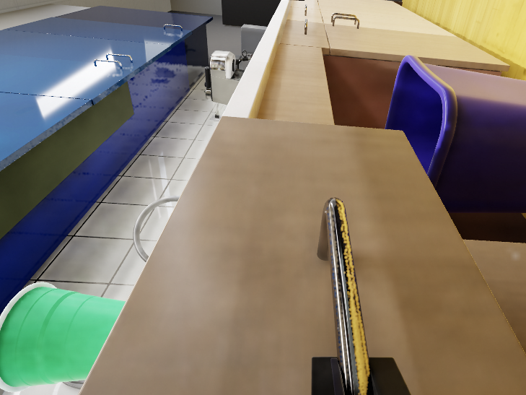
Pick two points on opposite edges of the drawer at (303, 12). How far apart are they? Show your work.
Physical size: about 15.0 cm
Edge pixels: (289, 11), (320, 14)
Apparent size = sqrt((320 - 289)^2 + (14 - 11)^2) = 31 px
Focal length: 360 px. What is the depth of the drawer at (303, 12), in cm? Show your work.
Depth = focal length * physical size / apparent size = 360 * 15.0 / 31 = 174.2 cm
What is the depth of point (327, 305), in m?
0.146
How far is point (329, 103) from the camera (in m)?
0.694
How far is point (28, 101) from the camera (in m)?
1.132
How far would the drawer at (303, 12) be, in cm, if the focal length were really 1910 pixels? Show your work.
Depth = focal length * physical size / apparent size = 1910 * 15.0 / 31 = 924.2 cm
